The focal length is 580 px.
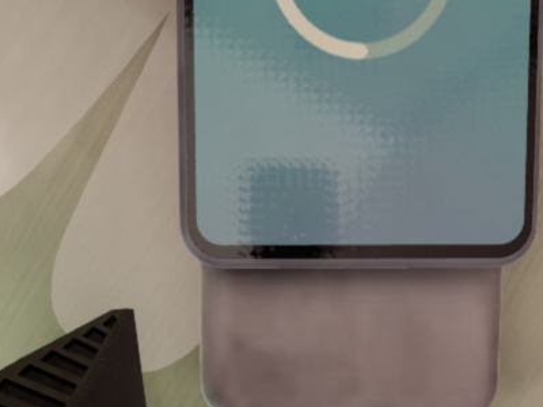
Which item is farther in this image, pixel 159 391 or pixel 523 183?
pixel 159 391

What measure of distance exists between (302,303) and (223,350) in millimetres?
20

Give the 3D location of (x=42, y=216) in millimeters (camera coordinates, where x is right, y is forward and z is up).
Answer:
(-65, 166, -4)

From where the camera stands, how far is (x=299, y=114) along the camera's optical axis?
11.4cm

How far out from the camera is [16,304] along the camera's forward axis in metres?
0.166

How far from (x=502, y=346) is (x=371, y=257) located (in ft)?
0.243

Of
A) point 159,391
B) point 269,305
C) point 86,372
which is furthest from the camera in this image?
point 159,391

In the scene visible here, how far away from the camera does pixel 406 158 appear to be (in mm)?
113

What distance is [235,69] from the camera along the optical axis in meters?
0.114

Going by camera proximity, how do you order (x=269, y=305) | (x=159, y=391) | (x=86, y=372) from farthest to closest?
1. (x=159, y=391)
2. (x=269, y=305)
3. (x=86, y=372)

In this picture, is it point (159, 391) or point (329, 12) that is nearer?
point (329, 12)

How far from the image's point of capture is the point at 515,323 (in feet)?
0.531

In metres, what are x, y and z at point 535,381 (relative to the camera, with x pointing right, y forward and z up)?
(0.077, 0.161, -0.052)

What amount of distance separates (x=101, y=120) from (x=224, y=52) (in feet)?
0.213

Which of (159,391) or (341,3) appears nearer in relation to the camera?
(341,3)

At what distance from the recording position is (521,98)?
11.3cm

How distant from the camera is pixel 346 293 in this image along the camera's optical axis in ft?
0.405

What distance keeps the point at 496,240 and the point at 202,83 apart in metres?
0.066

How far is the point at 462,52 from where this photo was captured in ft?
0.371

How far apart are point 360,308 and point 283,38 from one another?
0.058 meters

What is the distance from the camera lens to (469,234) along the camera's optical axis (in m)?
0.113

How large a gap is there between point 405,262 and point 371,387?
3.0cm

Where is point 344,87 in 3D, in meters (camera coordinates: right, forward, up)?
(0.014, 0.114, 0.022)
